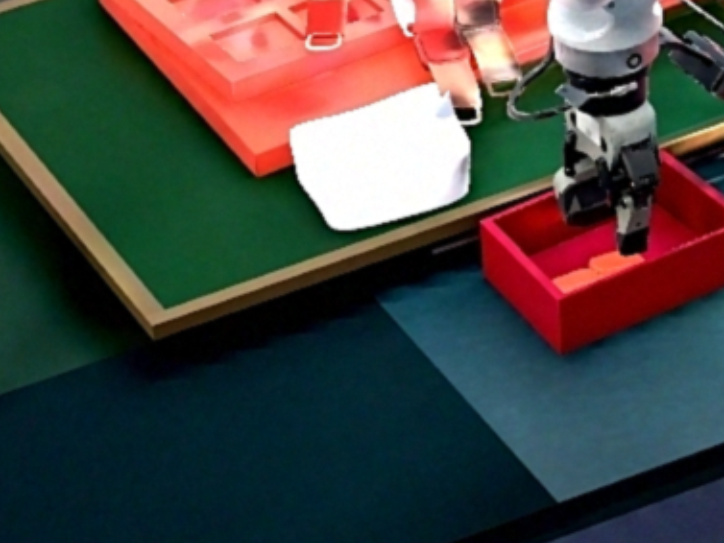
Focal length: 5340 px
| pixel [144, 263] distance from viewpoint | 3.9 meters |
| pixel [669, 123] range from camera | 4.0 meters |
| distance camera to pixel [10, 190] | 4.1 meters |
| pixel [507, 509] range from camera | 3.7 meters |
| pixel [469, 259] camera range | 4.0 meters |
